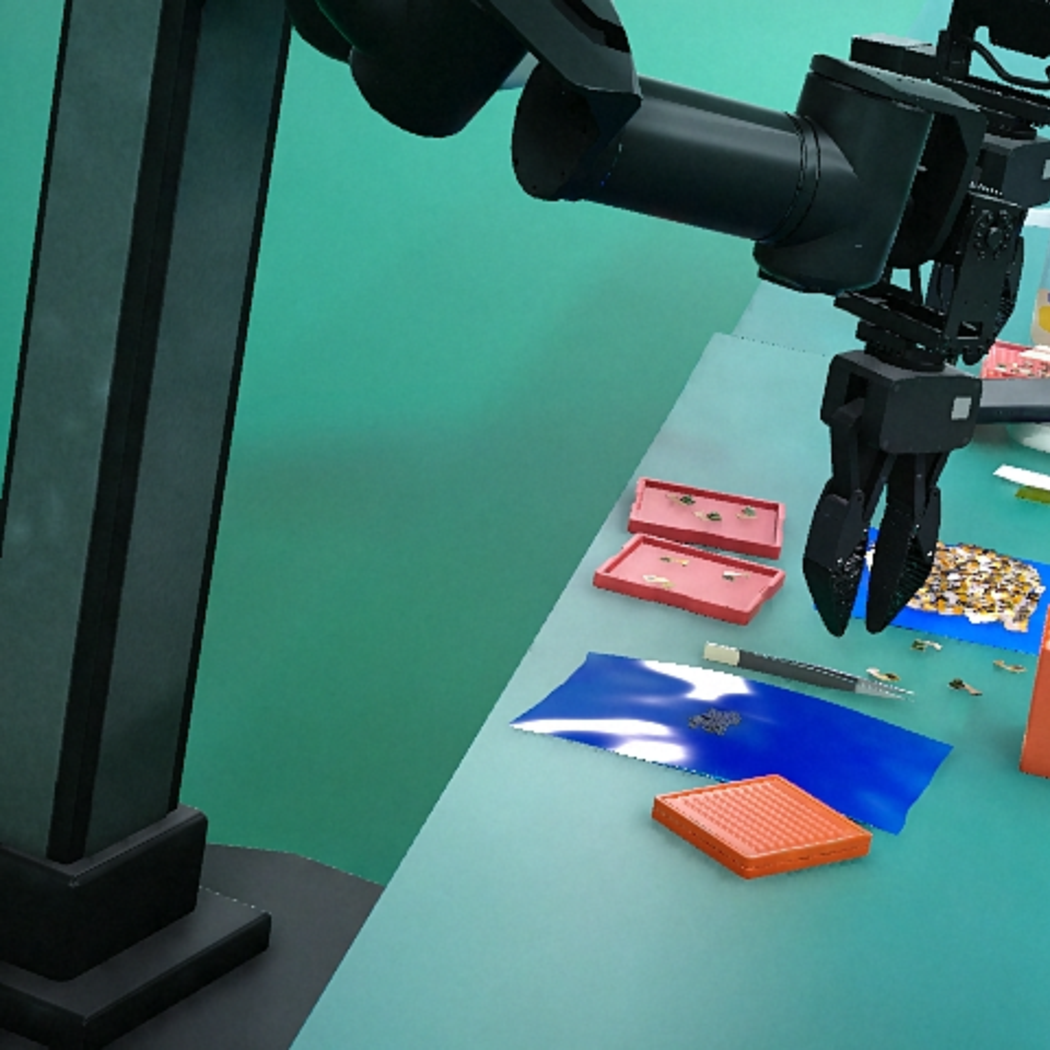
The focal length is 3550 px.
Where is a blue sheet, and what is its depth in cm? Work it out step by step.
Pixel: (775, 729)
Edges: (562, 682), (927, 786)
Size in the image = sqrt((927 - 562)^2 + (786 - 682)^2) = 380 px
Physical size: about 22.1 cm
Distance from the camera = focal length * physical size / size in the image = 3550 * 22.1 / 380 = 206.5 cm
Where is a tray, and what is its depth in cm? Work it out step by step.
Pixel: (663, 512)
Edges: (632, 504), (782, 532)
Size in the image = sqrt((782 - 632)^2 + (532 - 504)^2) = 153 px
Physical size: about 10.2 cm
Distance from the camera = focal length * physical size / size in the image = 3550 * 10.2 / 153 = 236.7 cm
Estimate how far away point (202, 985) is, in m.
2.605
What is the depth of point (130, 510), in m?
2.441
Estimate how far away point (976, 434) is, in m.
2.723
